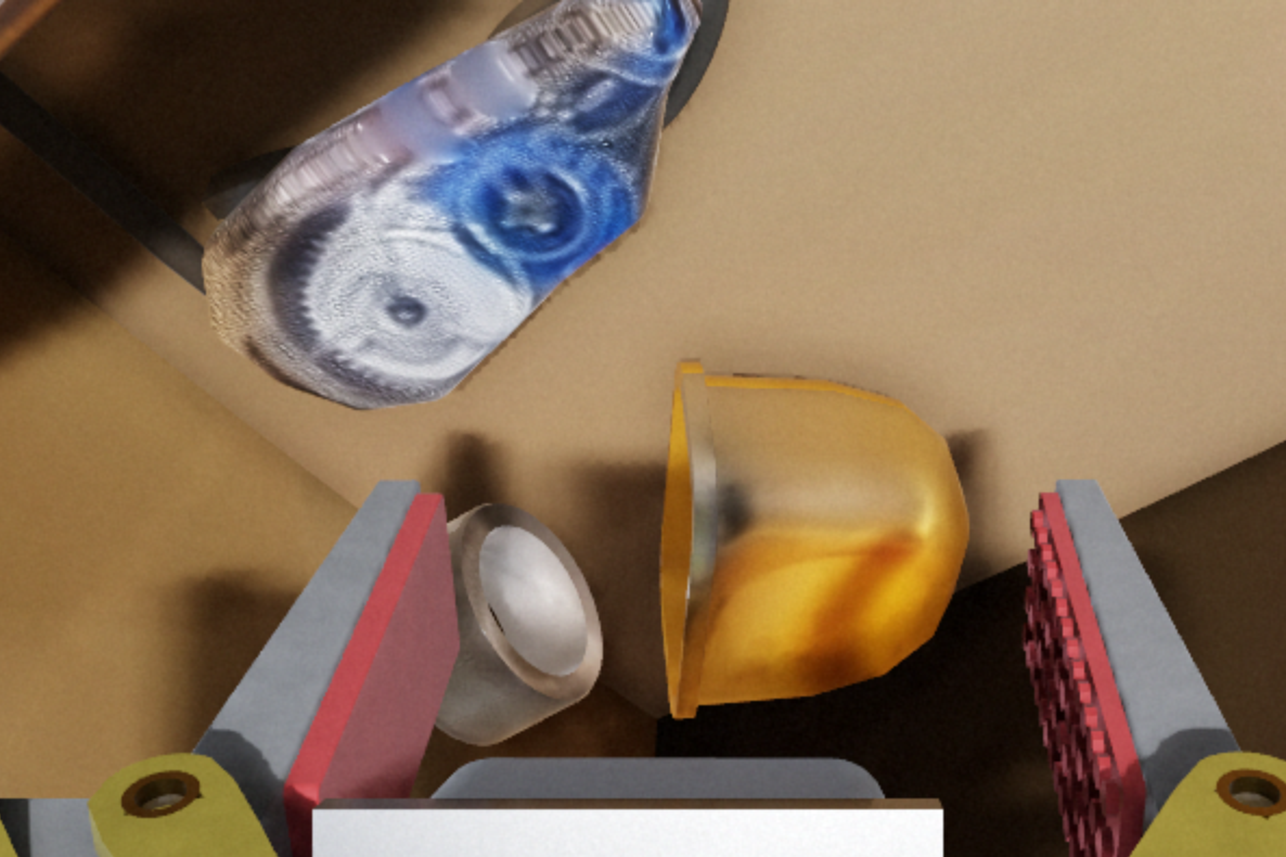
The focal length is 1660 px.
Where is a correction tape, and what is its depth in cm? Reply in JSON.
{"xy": [335, 254], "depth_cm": 23.4}
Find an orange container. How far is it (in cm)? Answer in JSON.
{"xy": [781, 506], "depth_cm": 25.9}
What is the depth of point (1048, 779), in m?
0.29
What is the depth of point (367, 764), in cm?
15.8
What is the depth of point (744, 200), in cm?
25.8
